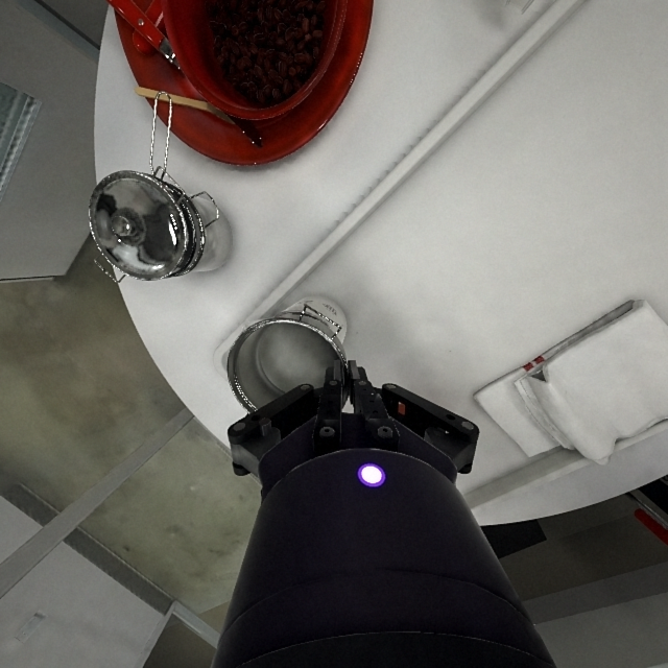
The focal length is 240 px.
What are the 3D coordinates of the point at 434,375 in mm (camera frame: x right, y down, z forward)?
(139, 57, 335)

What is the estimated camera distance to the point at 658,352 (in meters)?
0.268

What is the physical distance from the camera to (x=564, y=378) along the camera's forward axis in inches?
11.60

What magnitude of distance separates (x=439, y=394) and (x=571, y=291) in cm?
19.4

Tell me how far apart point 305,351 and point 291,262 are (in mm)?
150

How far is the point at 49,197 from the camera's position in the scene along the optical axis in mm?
880

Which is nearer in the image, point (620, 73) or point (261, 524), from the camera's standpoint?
point (261, 524)

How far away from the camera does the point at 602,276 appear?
0.273 metres

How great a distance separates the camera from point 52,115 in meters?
0.714

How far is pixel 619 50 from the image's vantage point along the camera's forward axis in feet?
0.719

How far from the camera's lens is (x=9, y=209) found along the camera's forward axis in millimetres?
820

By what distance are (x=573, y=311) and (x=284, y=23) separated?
1.396ft

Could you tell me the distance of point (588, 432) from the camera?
0.965 ft

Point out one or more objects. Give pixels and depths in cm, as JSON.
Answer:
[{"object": "silver lid", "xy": [139, 236], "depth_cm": 22.8}, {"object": "white folded cloth", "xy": [569, 386], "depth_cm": 29.7}, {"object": "red bowl", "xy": [190, 49], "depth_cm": 22.7}]

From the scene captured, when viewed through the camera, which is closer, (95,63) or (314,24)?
(314,24)

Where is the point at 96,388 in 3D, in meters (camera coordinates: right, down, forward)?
(-1.386, 0.320, 1.412)

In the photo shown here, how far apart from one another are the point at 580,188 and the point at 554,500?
44.1 centimetres

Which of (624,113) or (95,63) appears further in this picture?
(95,63)
